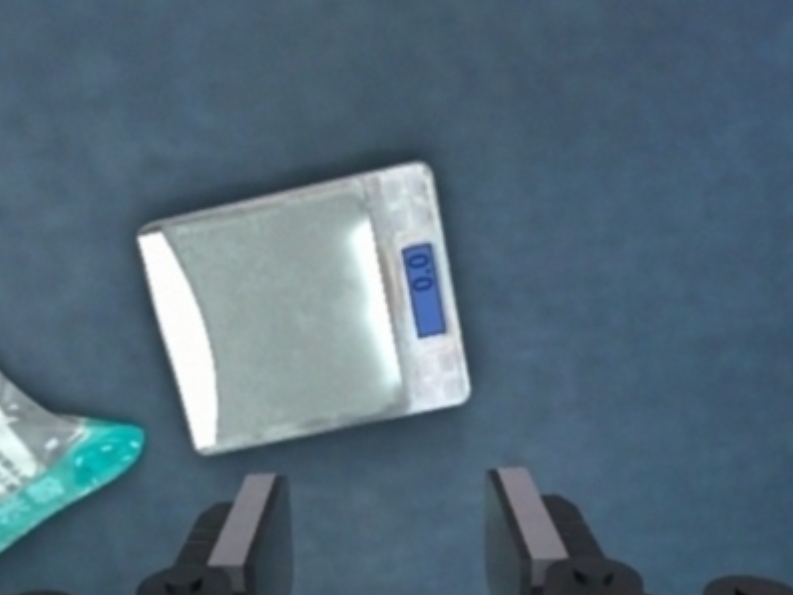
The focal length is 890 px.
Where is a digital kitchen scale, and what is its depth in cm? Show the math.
Pixel: (246, 274)
Opposite edges: (164, 341), (451, 279)
Size in the image = √((451 − 164)² + (341 − 279)²) = 294 px
Real size ≈ 12.5 cm
Depth = focal length × real size ÷ size in the image = 890 × 12.5 ÷ 294 = 37.8 cm
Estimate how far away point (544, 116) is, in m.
0.363
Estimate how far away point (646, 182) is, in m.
0.370
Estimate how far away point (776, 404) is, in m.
0.398
